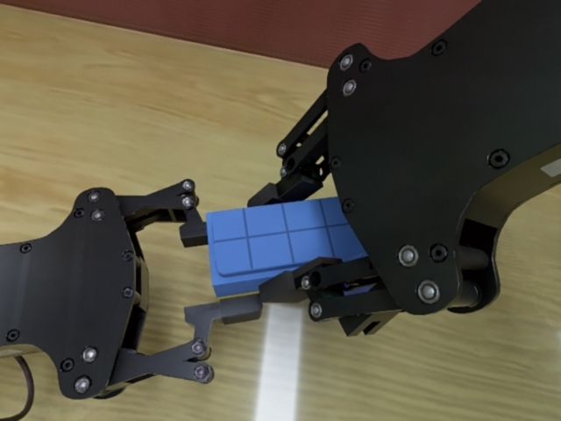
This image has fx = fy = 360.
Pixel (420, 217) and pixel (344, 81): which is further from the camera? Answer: pixel (344, 81)
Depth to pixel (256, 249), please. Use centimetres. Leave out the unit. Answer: 13.8
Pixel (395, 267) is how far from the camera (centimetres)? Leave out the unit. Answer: 9.5
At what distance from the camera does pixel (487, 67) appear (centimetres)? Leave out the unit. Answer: 8.5
